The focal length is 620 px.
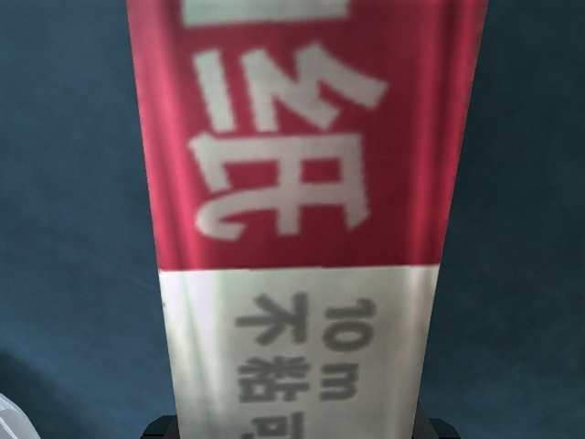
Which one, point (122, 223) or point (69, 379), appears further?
point (69, 379)

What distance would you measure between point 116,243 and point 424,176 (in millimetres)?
135

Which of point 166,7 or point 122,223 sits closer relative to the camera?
point 166,7

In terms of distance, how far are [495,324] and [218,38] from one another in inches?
6.76

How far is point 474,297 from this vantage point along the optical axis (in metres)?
0.207

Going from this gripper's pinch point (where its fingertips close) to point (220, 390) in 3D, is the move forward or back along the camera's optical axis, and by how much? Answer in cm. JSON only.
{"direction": "back", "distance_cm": 4.1}

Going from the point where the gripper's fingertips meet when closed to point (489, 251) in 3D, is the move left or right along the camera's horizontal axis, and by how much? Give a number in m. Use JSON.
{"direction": "right", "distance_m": 0.060}

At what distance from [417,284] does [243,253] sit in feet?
0.085

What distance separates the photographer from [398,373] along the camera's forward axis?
0.330 feet

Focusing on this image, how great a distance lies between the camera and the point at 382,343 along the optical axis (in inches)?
3.82

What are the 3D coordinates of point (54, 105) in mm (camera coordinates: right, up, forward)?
(-65, 31, 169)

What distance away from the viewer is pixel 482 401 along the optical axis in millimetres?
235

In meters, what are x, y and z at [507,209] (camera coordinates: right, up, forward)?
(0.065, 0.003, 0.188)

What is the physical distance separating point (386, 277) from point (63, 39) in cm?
11.4

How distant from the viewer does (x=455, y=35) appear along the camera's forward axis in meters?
0.071

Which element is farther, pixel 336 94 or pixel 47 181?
pixel 47 181

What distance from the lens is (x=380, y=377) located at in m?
0.101

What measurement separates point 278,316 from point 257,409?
21 mm

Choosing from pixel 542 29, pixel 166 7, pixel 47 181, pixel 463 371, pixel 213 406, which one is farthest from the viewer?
pixel 463 371

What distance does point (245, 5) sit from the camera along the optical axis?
70 mm

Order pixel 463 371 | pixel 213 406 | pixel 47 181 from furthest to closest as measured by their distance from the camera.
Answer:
1. pixel 463 371
2. pixel 47 181
3. pixel 213 406

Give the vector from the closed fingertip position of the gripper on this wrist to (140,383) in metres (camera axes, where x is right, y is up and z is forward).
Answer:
(-0.058, -0.008, 0.085)

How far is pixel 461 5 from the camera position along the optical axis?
70mm

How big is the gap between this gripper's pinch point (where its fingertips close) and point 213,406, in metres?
0.047

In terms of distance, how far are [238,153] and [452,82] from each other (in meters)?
0.028

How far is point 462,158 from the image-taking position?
178 millimetres

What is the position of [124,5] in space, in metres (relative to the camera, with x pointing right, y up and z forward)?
(-0.042, 0.054, 0.154)
